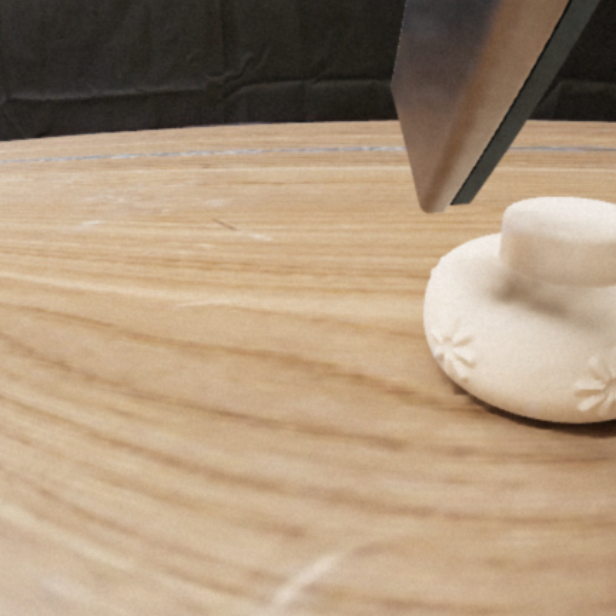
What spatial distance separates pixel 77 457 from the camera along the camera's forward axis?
0.216ft

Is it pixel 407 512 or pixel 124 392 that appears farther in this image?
pixel 124 392

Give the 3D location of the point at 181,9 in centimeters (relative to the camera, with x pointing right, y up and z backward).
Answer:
(-16.4, 38.5, -55.8)

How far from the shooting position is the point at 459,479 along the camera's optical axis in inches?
2.41

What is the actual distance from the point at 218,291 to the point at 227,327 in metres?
0.020

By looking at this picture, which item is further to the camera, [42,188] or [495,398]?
[42,188]

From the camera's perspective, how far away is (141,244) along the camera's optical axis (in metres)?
0.157

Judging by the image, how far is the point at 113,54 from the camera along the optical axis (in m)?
0.610

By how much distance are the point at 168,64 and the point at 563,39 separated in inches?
26.61

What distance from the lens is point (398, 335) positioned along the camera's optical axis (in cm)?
9.7

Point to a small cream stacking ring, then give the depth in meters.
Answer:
[555,291], 0.068 meters

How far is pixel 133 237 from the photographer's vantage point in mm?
165

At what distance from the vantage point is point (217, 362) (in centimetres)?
9.1

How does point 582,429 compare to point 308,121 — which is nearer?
point 582,429

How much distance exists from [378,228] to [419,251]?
0.026 m

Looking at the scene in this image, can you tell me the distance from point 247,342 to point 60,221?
135 millimetres

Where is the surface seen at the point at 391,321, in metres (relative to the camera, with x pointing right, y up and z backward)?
(0.017, -0.003, -0.103)

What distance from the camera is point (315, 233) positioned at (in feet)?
0.530
